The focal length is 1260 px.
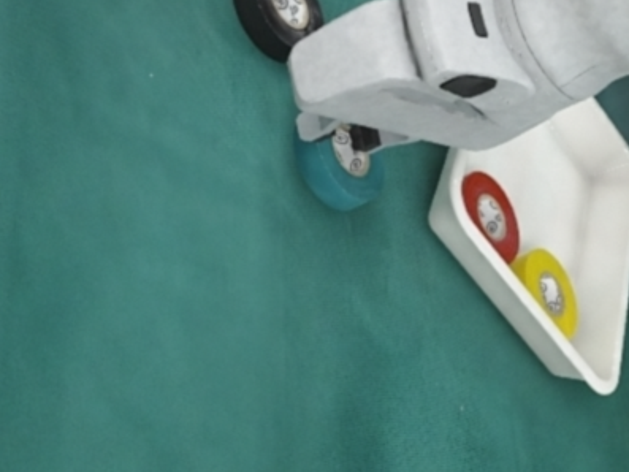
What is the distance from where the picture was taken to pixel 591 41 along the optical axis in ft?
2.169

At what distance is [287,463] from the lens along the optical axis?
2.335 ft

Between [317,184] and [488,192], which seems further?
[488,192]

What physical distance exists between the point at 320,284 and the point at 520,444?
0.222 meters

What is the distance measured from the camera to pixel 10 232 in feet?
2.010

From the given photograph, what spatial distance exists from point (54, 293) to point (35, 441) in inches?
2.97

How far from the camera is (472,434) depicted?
866 millimetres

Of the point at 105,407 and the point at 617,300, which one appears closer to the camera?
the point at 105,407

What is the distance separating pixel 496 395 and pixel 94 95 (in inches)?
15.12

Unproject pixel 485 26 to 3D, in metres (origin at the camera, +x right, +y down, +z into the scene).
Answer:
(0.092, -0.113, 0.673)

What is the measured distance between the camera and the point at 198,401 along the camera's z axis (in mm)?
674

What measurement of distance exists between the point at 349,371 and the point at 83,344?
210 millimetres

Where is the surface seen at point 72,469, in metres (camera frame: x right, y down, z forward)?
(-0.113, 0.109, 0.595)

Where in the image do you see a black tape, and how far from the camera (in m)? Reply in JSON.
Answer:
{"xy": [262, 19], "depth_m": 0.805}

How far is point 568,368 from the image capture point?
3.129 feet

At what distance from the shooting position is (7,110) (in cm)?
63.6

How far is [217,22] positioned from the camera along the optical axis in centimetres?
79.7

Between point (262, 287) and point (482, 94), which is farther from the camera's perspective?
point (262, 287)
